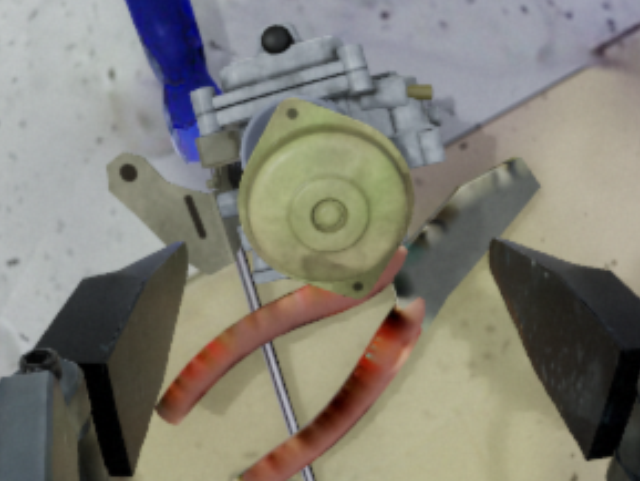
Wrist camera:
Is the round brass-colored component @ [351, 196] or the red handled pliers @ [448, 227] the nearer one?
The round brass-colored component.
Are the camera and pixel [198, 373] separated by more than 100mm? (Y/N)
Y.
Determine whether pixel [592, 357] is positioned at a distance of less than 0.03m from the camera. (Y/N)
N.
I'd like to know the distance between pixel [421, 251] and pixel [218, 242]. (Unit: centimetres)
8cm.
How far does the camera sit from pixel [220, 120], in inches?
7in.
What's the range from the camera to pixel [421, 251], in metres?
0.23m.
